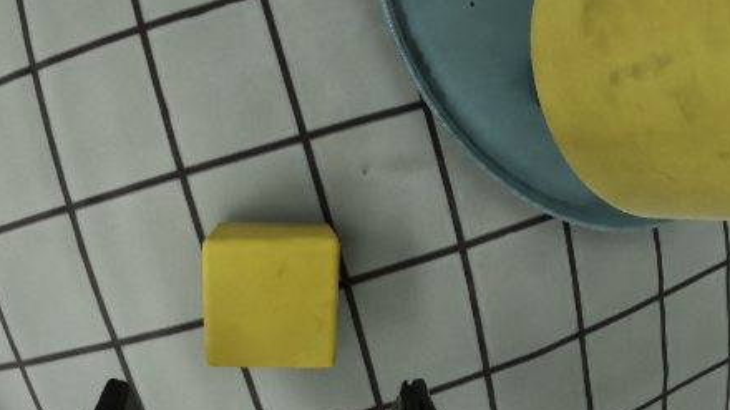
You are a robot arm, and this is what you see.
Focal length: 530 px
The gap from the gripper tips to the yellow block seen at <292, 284> is around 3.0cm.
The approach-axis offset between the TCP and point <100, 218> is 6.0cm.
In the photo, point <100, 218> is found to the left of the gripper.
